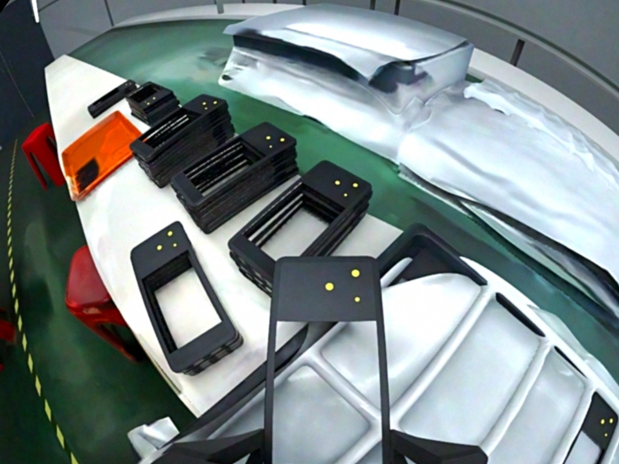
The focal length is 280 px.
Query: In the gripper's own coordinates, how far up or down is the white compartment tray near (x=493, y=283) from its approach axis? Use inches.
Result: up 3.6 inches
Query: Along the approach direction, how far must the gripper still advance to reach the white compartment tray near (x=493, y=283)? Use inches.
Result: about 4.2 inches
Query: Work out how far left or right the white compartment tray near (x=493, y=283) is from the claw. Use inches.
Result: right 6.8 inches
